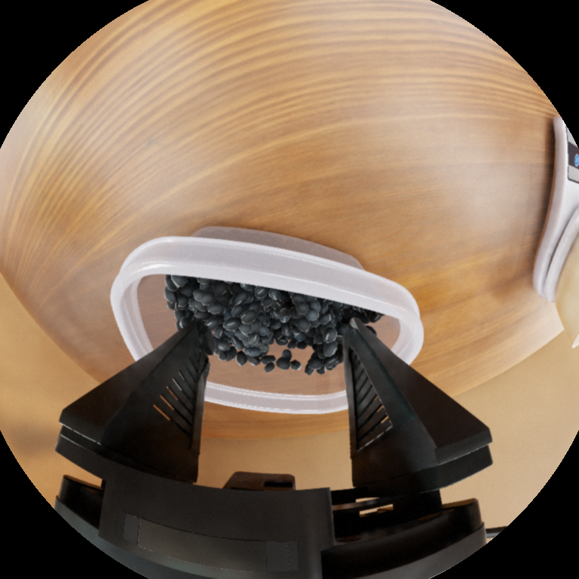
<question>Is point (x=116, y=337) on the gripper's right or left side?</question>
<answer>Left.</answer>
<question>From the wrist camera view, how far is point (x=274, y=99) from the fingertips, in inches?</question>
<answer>4.9 in.</answer>
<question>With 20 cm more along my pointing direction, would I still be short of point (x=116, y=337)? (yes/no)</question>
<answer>No.</answer>
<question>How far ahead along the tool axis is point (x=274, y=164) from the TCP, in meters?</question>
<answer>0.061 m.</answer>
